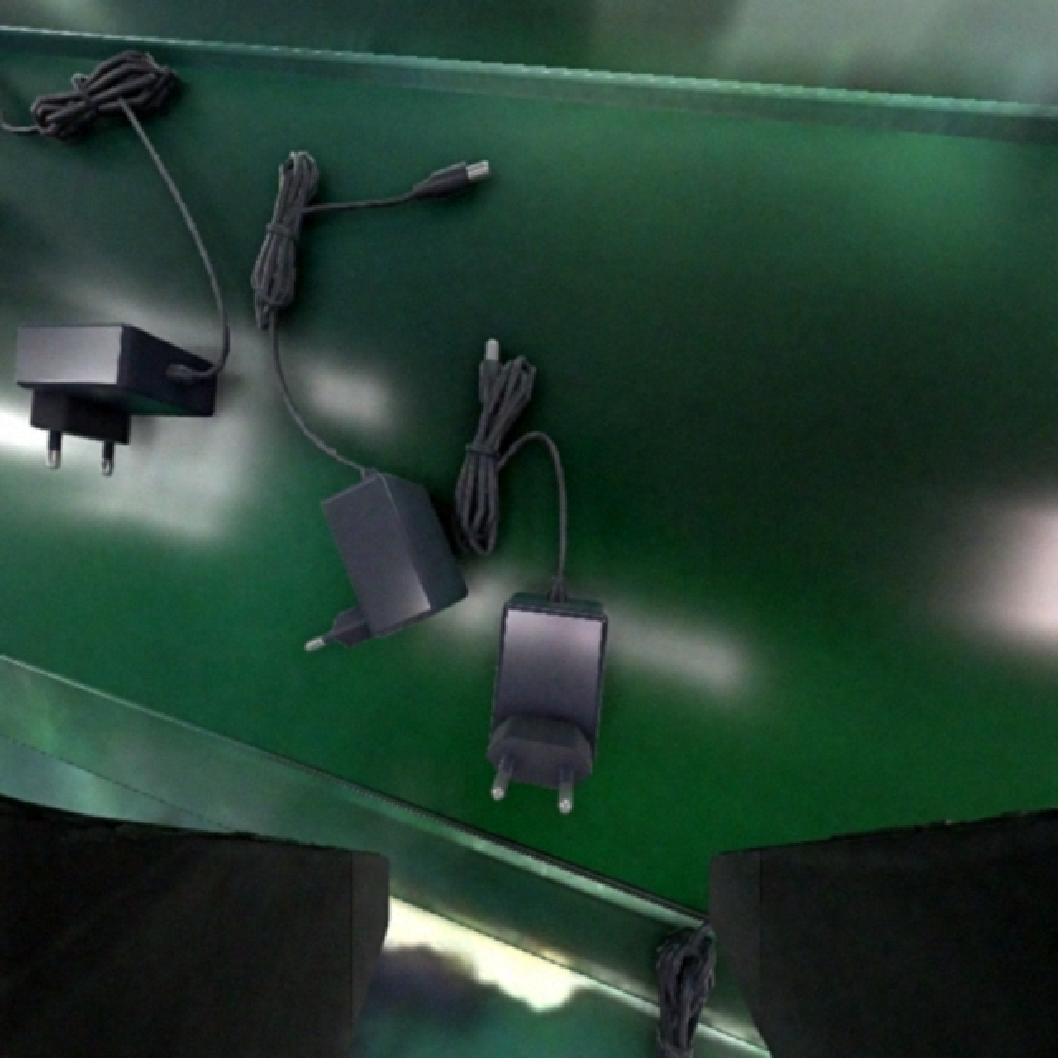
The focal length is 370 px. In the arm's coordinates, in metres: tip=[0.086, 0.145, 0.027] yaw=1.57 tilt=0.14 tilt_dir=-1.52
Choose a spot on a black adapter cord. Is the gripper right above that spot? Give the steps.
Black adapter cord: pixel (134, 91)
Where the gripper would land: (563, 687)
Gap right in the image: about -0.210 m
Gap up in the image: about 0.270 m
Image right, in the arm's axes = (cos(yaw), sin(yaw)) = (cos(1.57), sin(1.57)) = (0.001, 1.000)
Image up, in the arm's axes = (-sin(yaw), cos(yaw)) = (-1.000, 0.001)
Move = gap right * image right + gap up * image up = -0.210 * (0.001, 1.000) + 0.270 * (-1.000, 0.001) = (-0.270, -0.210) m
Target = tip + move = (0.086, 0.145) + (-0.270, -0.210) = (-0.184, -0.065) m
Length of the move = sqrt((-0.270)^2 + (-0.210)^2) = 0.342 m
Lined up (within 0.02 m)? 0.342 >= 0.02, so no
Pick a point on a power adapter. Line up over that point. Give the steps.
Power adapter: pixel (88, 384)
Where the gripper would land: (563, 687)
Gap right in the image: about -0.188 m
Gap up in the image: about 0.113 m
Image right, in the arm's axes = (cos(yaw), sin(yaw)) = (cos(1.57), sin(1.57)) = (0.001, 1.000)
Image up, in the arm's axes = (-sin(yaw), cos(yaw)) = (-1.000, 0.001)
Move = gap right * image right + gap up * image up = -0.188 * (0.001, 1.000) + 0.113 * (-1.000, 0.001) = (-0.113, -0.188) m
Target = tip + move = (0.086, 0.145) + (-0.113, -0.188) = (-0.027, -0.043) m
Length of the move = sqrt((-0.113)^2 + (-0.188)^2) = 0.219 m
Lined up before the move (within 0.02 m)? 0.219 >= 0.02, so no
